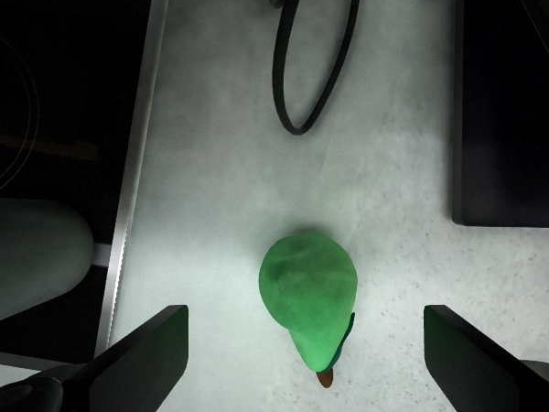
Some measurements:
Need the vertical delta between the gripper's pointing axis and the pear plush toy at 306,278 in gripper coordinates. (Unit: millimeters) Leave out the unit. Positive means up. 7
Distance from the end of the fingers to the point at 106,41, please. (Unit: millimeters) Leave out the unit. 244
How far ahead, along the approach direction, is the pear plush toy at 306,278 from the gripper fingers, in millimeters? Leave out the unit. 30
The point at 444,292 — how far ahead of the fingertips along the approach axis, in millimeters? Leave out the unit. 95
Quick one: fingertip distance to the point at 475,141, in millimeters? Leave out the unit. 167
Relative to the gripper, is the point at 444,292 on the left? No.
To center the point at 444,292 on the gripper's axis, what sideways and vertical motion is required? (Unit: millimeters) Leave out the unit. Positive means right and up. (105, -22)
